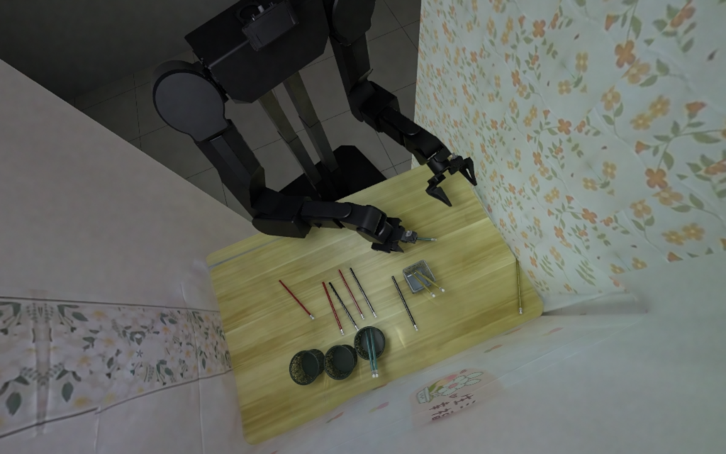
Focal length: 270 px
depth at the spot at 324,42: 611 millimetres
farther from viewpoint the spot at 511,294 vs the spot at 264,165: the spot at 264,165
depth reading for the round mesh holder at 311,360: 859 millimetres
the spot at 270,208 or the spot at 384,82 farther away: the spot at 384,82
the spot at 377,306 distance to camera: 887 millimetres
true distance the spot at 511,294 to the round mesh holder at 311,360: 656 millimetres
